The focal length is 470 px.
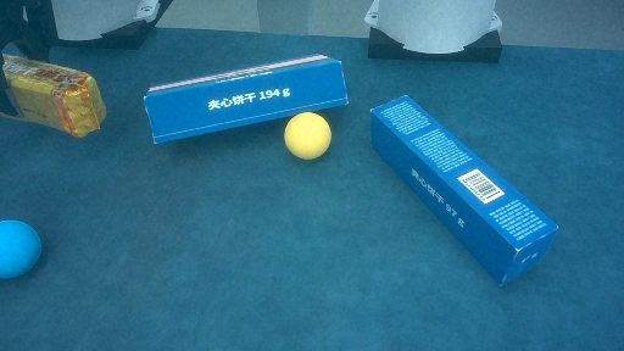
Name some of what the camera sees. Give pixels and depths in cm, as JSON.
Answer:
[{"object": "yellow ball", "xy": [301, 141], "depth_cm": 48.2}, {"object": "blue oreo box", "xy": [506, 218], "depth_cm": 38.0}, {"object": "yellow cookie pack", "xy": [65, 111], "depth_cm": 45.4}]

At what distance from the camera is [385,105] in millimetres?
488

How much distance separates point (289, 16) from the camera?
0.847 metres

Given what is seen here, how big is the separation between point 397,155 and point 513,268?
5.96 inches

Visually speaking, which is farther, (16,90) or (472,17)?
(472,17)

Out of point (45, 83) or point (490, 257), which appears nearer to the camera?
point (490, 257)

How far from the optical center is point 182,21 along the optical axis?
2235mm

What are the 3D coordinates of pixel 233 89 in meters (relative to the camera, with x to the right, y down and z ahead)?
(-0.079, -0.087, 0.478)

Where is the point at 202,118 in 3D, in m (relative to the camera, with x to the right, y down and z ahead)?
(-0.111, -0.057, 0.480)

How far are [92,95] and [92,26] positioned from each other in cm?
24.8

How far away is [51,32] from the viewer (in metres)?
0.492

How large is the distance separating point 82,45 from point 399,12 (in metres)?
0.454

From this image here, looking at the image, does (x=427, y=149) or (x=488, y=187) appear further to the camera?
(x=427, y=149)

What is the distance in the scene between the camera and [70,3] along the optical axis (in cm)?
64.1

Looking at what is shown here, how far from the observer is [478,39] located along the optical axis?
0.622m

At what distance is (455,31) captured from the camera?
0.597m

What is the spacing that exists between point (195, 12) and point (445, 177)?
2.146 m

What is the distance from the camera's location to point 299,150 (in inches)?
19.23
